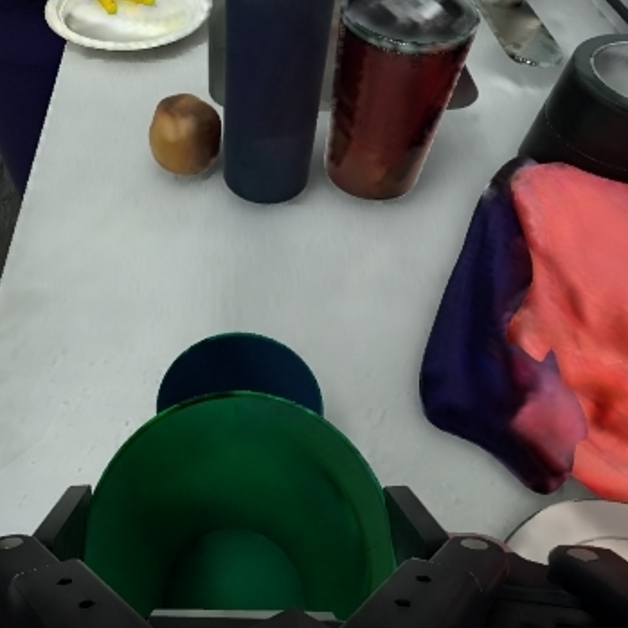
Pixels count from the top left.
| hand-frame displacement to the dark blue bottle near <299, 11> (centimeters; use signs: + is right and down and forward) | (4.0, -22.8, 17.7) |
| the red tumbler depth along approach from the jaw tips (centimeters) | 23.0 |
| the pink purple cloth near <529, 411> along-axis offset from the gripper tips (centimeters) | 18.4 |
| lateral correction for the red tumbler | right |
